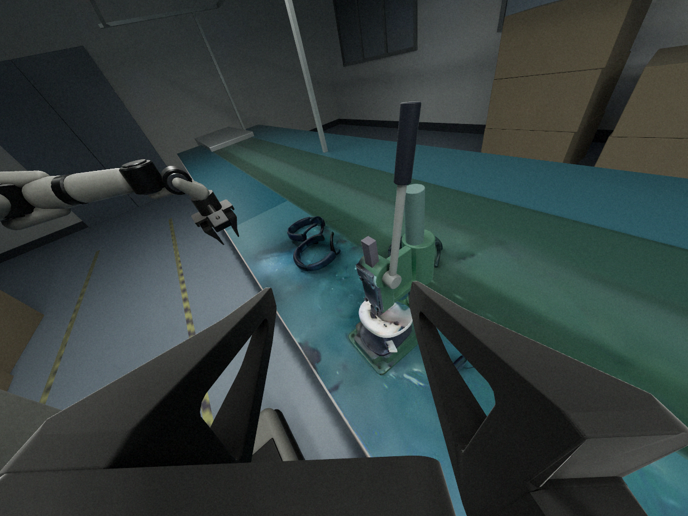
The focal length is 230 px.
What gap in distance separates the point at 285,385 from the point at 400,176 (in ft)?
4.304

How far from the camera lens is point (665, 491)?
31.2cm

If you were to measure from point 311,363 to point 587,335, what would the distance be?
0.572 m

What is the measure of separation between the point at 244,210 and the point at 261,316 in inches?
52.24

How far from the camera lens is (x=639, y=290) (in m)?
0.523

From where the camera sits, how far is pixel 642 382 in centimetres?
40.3

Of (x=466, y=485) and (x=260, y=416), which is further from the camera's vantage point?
(x=260, y=416)

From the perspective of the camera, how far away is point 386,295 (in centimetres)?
43.5

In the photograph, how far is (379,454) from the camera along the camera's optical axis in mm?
395

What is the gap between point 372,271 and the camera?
1.280ft

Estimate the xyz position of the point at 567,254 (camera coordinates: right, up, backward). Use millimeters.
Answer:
(590, 9, -633)

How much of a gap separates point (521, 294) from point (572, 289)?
0.107 meters

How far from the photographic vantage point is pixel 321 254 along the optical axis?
0.845 m

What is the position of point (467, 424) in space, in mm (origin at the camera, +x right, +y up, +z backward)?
(43, -58, -82)

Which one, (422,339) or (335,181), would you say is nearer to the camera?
(422,339)

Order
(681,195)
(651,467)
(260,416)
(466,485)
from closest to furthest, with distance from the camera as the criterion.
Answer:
(466,485) → (651,467) → (681,195) → (260,416)

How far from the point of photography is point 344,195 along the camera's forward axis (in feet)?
3.851
